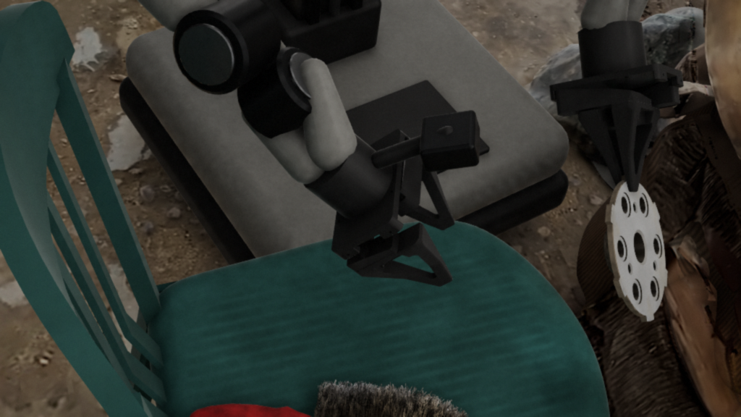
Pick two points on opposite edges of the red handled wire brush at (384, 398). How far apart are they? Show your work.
Physical size ≈ 10.9 cm
Edges: (317, 398), (440, 398)
Size in the image = 440 - 317 = 123 px
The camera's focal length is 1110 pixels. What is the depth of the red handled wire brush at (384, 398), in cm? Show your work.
Depth = focal length × physical size / size in the image = 1110 × 10.9 / 123 = 98.4 cm
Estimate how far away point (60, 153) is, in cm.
167.0
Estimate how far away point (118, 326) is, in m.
1.480
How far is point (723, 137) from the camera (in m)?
1.345
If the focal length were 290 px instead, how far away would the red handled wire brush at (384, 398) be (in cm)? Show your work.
Depth = focal length × physical size / size in the image = 290 × 10.9 / 123 = 25.7 cm
